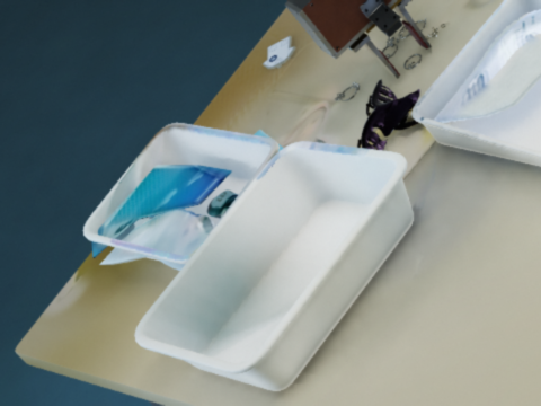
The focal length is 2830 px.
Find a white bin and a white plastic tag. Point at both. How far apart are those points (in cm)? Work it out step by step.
White bin: pixel (275, 261), depth ≈ 339.1 cm
White plastic tag: pixel (283, 47), depth ≈ 373.4 cm
Gap in the image plane ≈ 27.4 cm
Depth gap = 373.4 - 339.1 = 34.3 cm
Total distance = √(gap in the image plane² + depth gap²) = √(27.4² + 34.3²) = 43.9 cm
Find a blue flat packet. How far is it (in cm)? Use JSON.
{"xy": [186, 191], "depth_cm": 353.7}
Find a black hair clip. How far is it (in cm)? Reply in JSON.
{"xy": [395, 117], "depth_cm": 341.2}
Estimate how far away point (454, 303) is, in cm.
313.7
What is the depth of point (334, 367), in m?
3.186
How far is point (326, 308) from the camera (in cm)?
320.8
